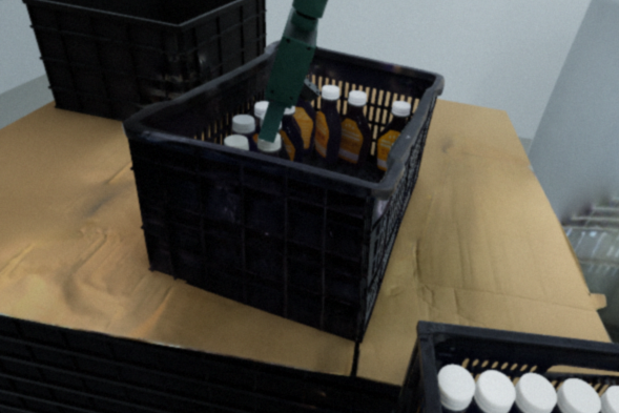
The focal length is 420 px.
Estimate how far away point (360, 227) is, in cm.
48.8
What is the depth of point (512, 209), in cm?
93.4
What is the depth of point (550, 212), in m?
0.95
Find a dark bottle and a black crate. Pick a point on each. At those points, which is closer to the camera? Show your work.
Dark bottle: pixel (327, 123), depth ≈ 89.1 cm
Black crate: pixel (298, 253), depth ≈ 53.9 cm
Compare the depths: 53.9 < 89.1
Answer: black crate
